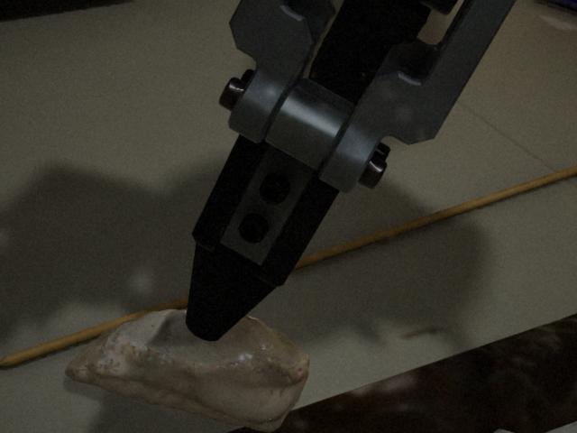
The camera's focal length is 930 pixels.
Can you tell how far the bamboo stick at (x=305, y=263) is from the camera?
32.6 cm
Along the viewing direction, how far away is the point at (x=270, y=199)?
16.5 cm
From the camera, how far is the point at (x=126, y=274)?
32.4 cm
